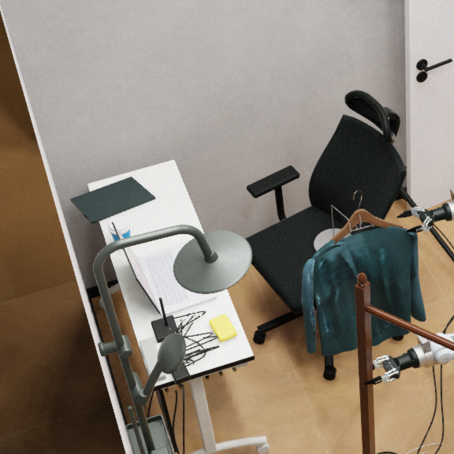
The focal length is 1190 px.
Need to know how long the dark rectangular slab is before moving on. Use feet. 1.0 ft
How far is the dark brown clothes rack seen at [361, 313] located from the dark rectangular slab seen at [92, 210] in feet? 5.7 ft
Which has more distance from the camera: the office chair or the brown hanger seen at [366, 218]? the office chair
